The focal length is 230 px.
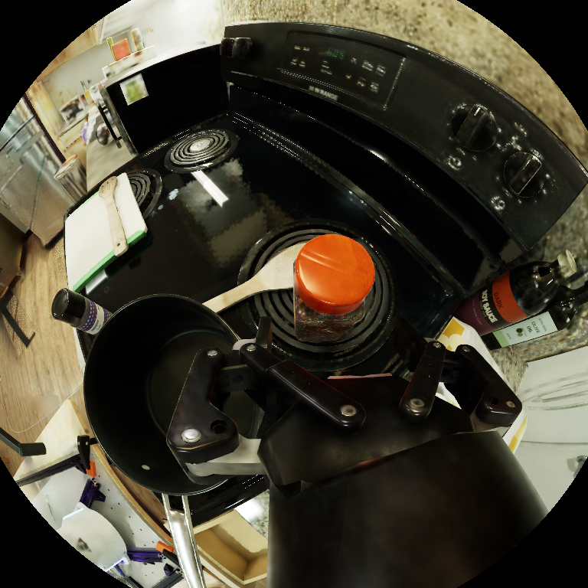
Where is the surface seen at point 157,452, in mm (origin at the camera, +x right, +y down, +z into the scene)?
(-150, 175, 181)

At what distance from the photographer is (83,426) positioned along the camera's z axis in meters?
0.339

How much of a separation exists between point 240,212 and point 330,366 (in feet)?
0.926

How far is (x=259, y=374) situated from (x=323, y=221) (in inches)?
12.33

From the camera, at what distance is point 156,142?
0.496 m

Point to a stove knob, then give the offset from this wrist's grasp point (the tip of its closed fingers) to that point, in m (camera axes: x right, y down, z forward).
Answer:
(524,176), offset (0.198, -0.136, -0.044)

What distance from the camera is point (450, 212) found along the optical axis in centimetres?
27.0

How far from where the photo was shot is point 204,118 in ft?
1.762

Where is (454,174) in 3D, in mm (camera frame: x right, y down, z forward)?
(198, -148, 211)

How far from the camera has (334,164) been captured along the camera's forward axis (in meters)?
0.389

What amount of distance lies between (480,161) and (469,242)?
0.409ft

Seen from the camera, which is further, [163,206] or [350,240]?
[163,206]

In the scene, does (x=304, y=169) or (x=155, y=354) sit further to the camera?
(x=304, y=169)

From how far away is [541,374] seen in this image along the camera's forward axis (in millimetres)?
315

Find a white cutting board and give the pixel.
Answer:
(93, 230)

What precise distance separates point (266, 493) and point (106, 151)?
3.792ft

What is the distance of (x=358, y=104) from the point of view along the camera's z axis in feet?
0.809

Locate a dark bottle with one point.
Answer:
[480,311]

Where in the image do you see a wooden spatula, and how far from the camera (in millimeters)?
(117,234), 321 millimeters

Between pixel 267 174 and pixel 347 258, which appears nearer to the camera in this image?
pixel 347 258

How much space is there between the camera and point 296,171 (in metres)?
0.414
